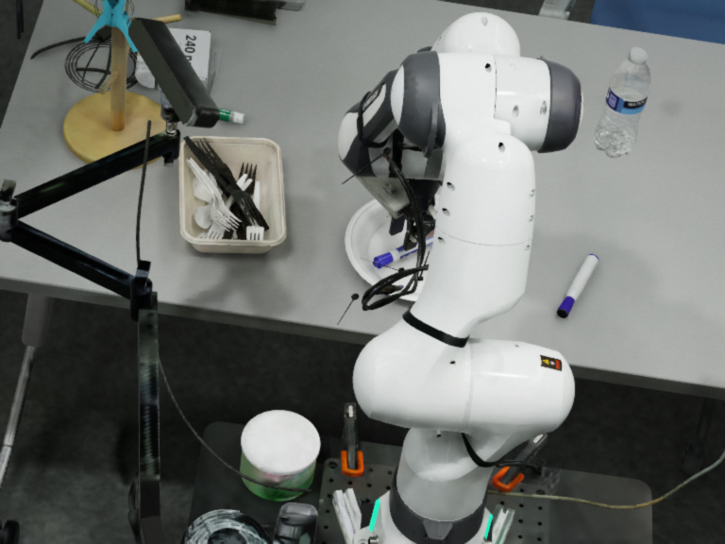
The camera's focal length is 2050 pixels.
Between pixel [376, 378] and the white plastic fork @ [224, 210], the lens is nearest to pixel [376, 378].
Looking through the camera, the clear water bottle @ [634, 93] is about 3.12m away.
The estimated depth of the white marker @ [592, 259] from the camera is 3.05m.
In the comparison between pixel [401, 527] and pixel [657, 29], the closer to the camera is pixel [401, 527].
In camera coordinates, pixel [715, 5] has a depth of 3.69m.
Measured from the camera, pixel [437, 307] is 2.30m away.
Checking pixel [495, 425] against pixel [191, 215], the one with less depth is pixel [495, 425].
